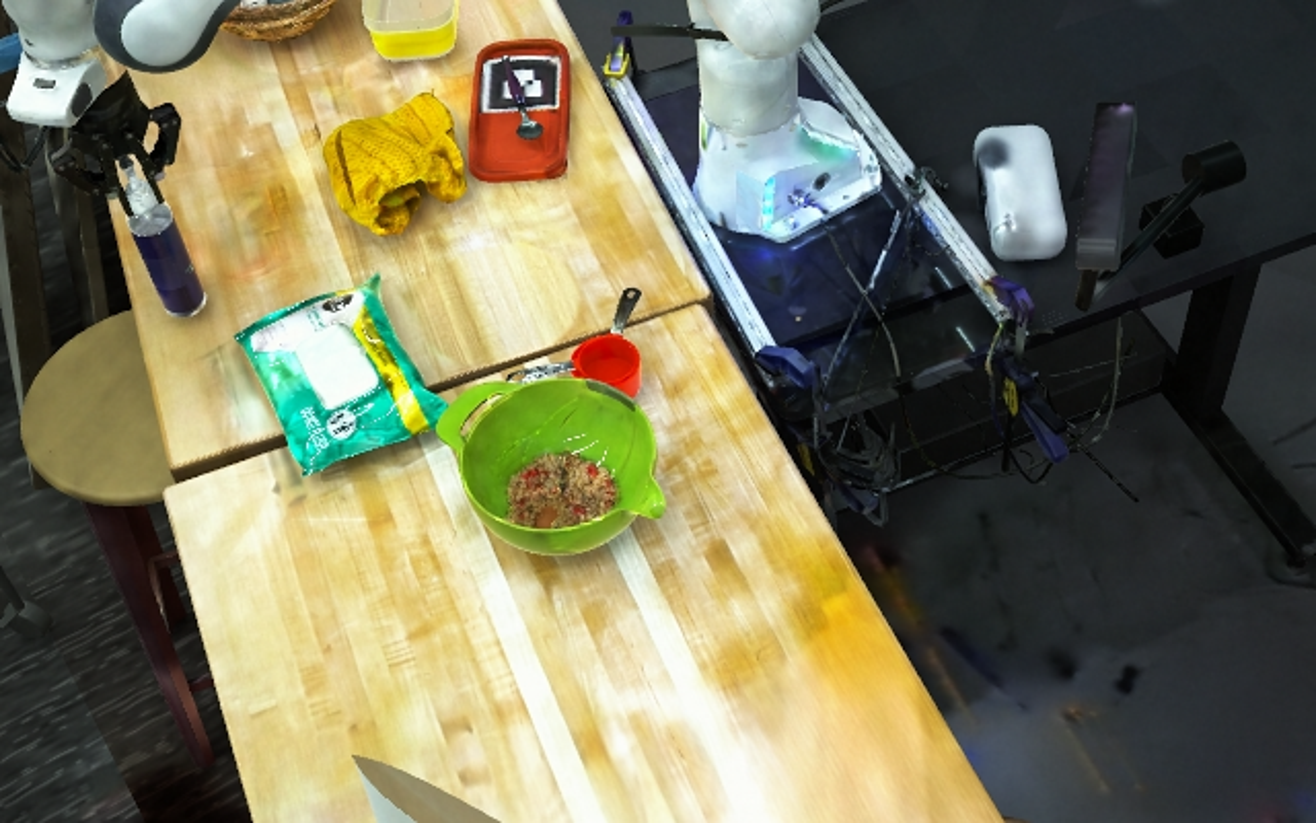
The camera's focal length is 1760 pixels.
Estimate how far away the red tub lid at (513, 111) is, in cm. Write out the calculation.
Actual span: about 11.9 cm
Opposite edges: (471, 111), (569, 111)
Span in the image = 569 - 471 = 98 px
Distance from the camera = focal length * actual span / span in the image = 1760 * 11.9 / 98 = 213.7 cm
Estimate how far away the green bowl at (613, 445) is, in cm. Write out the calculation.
Actual span: about 19.3 cm
Opposite edges: (466, 498), (645, 415)
Span in the image = sqrt((645 - 466)^2 + (498 - 415)^2) = 197 px
Distance from the camera = focal length * actual span / span in the image = 1760 * 19.3 / 197 = 172.4 cm
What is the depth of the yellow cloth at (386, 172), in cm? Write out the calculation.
Actual span: about 14.9 cm
Opposite edges: (333, 193), (456, 145)
Span in the image = sqrt((456 - 333)^2 + (193 - 145)^2) = 132 px
Distance from the camera = focal length * actual span / span in the image = 1760 * 14.9 / 132 = 198.7 cm
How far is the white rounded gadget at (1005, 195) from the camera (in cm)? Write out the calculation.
Actual span: about 9.6 cm
Opposite edges: (976, 201), (1058, 185)
Span in the image = sqrt((1058 - 976)^2 + (201 - 185)^2) = 84 px
Distance from the camera = focal length * actual span / span in the image = 1760 * 9.6 / 84 = 201.1 cm
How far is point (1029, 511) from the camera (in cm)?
288.2
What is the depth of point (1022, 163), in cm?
206.3
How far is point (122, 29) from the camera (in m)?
1.529
